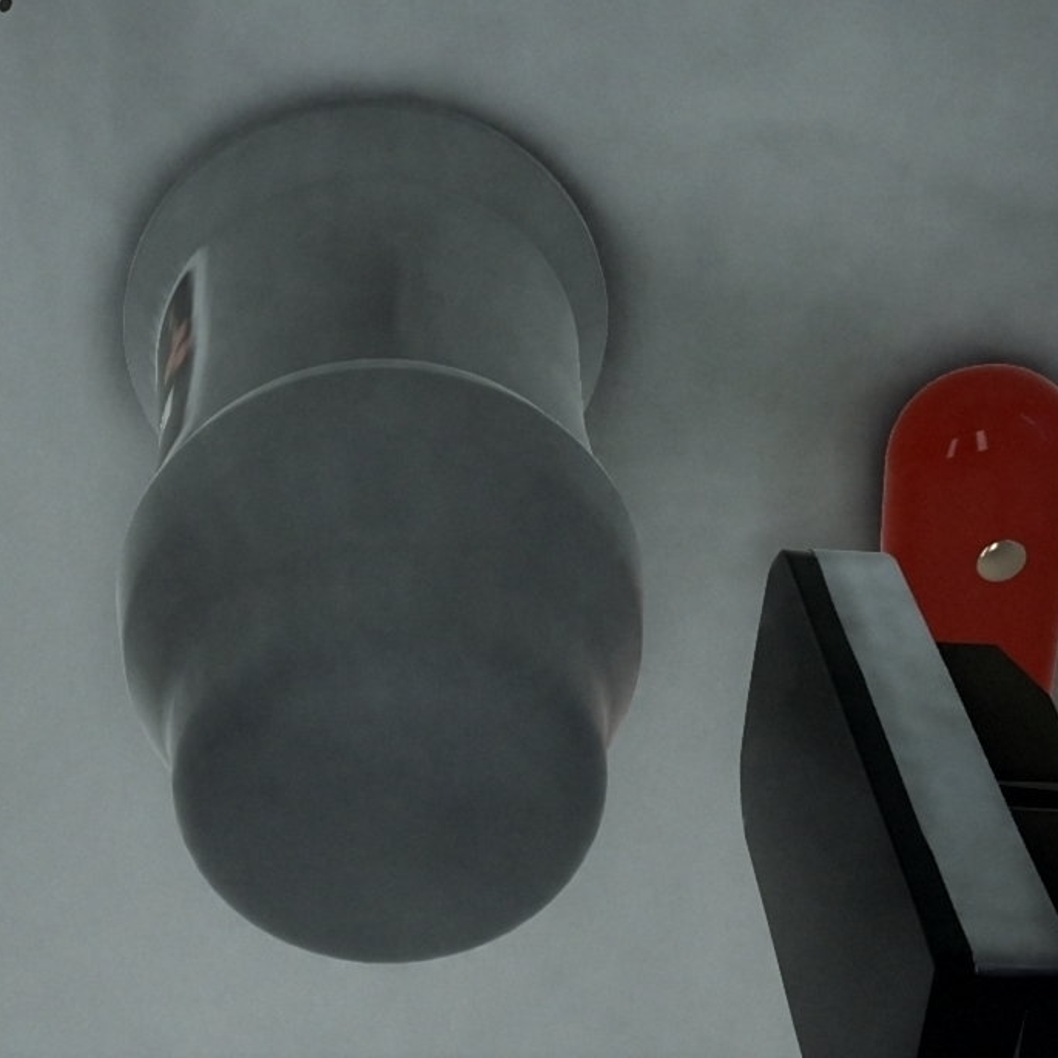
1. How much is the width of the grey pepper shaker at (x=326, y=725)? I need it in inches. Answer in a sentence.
Width-wise, the grey pepper shaker at (x=326, y=725) comes in at 1.4 inches.
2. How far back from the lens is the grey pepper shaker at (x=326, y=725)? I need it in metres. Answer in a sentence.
Looking through the camera, the grey pepper shaker at (x=326, y=725) is about 0.127 metres away.
